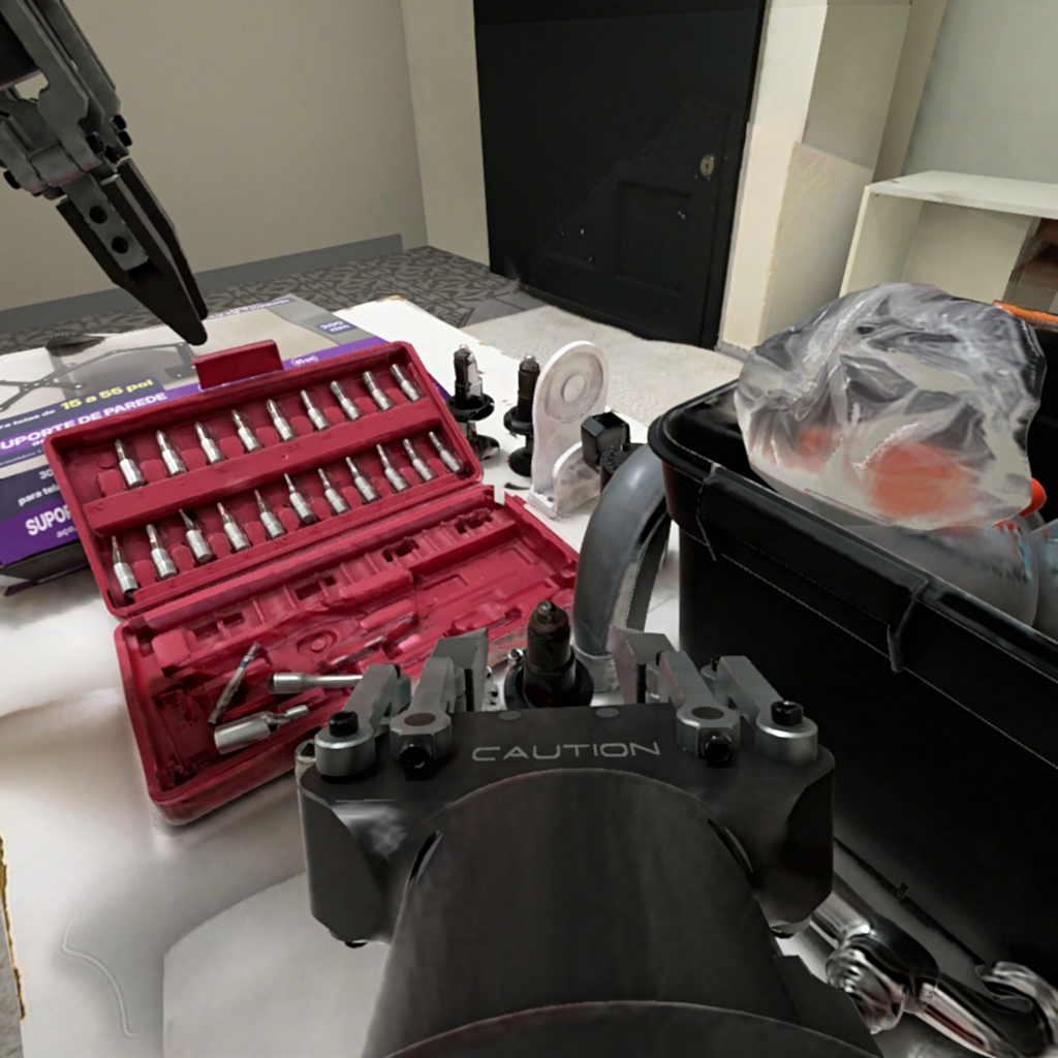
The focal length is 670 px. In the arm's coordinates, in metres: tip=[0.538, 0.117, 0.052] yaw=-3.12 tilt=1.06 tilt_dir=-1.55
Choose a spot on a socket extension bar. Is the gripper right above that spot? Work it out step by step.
Socket extension bar: pixel (274, 680)
Where the gripper would land: (550, 791)
Error right in the picture ~ -0.129 m
Error up in the picture ~ 0.047 m
Picture right, in the arm's axes = (cos(yaw), sin(yaw)) = (cos(-3.12), sin(-3.12)) = (-1.000, -0.022)
Picture up, in the arm's axes = (-sin(yaw), cos(yaw)) = (0.022, -1.000)
Move = error right * picture right + error up * picture up = -0.129 * (-1.000, -0.022) + 0.047 * (0.022, -1.000) = (0.130, -0.044) m
Target = tip + move = (0.538, 0.117) + (0.130, -0.044) = (0.668, 0.073) m
Length of the move = sqrt(0.130**2 + (-0.044)**2) = 0.137 m
Lined up (within 0.02 m)? 0.137 >= 0.02, so no
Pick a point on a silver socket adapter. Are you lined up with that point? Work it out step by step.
Silver socket adapter: pixel (247, 736)
Where the gripper would land: (550, 791)
Error right in the picture ~ -0.133 m
Error up in the picture ~ 0.017 m
Picture right, in the arm's axes = (cos(yaw), sin(yaw)) = (cos(-3.12), sin(-3.12)) = (-1.000, -0.022)
Picture up, in the arm's axes = (-sin(yaw), cos(yaw)) = (0.022, -1.000)
Move = error right * picture right + error up * picture up = -0.133 * (-1.000, -0.022) + 0.017 * (0.022, -1.000) = (0.133, -0.014) m
Target = tip + move = (0.538, 0.117) + (0.133, -0.014) = (0.671, 0.103) m
Length of the move = sqrt(0.133**2 + (-0.014)**2) = 0.134 m
Lined up (within 0.02 m)? 0.134 >= 0.02, so no
